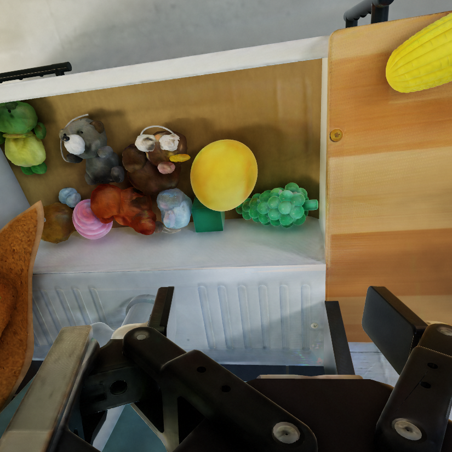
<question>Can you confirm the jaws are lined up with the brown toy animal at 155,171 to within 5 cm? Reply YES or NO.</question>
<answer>NO.</answer>
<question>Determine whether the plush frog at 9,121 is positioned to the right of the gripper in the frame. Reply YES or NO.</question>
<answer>NO.</answer>
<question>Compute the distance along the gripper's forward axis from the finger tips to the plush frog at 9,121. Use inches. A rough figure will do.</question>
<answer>Estimated 8 in.</answer>
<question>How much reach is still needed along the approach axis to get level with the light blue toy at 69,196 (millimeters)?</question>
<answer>238 mm in the pointing direction.</answer>
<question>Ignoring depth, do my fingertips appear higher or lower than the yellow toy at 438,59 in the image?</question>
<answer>In the image, the fingertips appear lower than the yellow toy at 438,59.</answer>
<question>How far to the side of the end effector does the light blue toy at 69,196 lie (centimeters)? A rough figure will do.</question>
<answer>Estimate: 18 cm left.</answer>
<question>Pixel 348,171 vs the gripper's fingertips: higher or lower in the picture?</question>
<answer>Pixel 348,171 is higher in the picture.</answer>
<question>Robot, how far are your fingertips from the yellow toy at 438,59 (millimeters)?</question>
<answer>154 mm, roughly.</answer>
